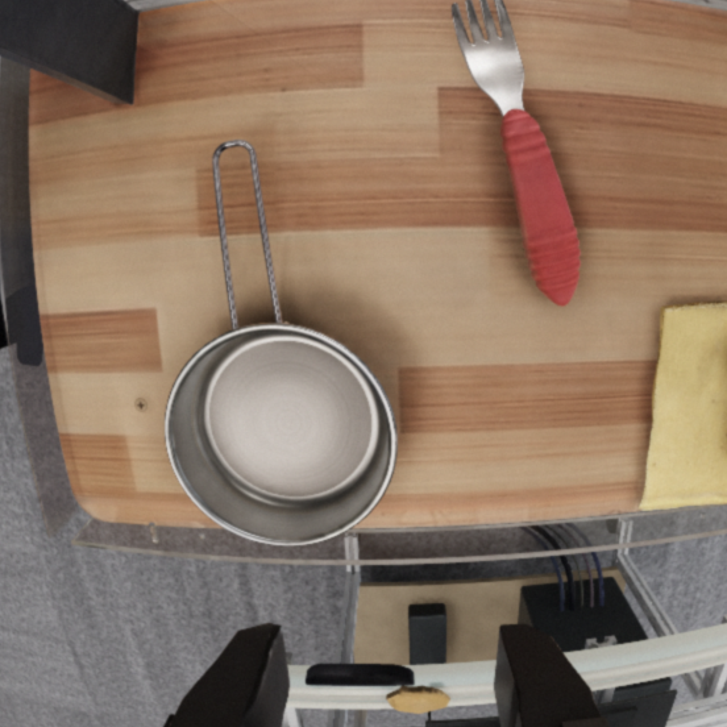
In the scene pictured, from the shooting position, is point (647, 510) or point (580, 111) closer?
point (580, 111)

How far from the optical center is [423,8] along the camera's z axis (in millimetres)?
213

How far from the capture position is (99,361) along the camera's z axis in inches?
10.23

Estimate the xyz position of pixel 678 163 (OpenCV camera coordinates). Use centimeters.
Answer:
(14.1, -8.9, 22.2)

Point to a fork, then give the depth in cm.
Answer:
(543, 219), 21.6 cm

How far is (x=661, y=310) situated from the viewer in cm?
23.6

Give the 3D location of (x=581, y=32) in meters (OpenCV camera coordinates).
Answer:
(0.093, -0.145, 0.211)

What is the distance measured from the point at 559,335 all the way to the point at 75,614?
1186 mm

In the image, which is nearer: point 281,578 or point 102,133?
point 102,133

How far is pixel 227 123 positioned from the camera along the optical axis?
0.23 metres

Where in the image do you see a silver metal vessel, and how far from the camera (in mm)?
(318, 470), 264 mm

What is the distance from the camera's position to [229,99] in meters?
0.23

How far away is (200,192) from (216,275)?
0.04 meters

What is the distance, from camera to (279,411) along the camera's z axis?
25.8 cm

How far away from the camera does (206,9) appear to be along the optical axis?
8.58 inches

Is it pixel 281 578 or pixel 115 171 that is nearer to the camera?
pixel 115 171

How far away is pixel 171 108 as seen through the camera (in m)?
0.23

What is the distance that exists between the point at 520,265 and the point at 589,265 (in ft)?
0.10

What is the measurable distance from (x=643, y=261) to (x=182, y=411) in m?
0.21
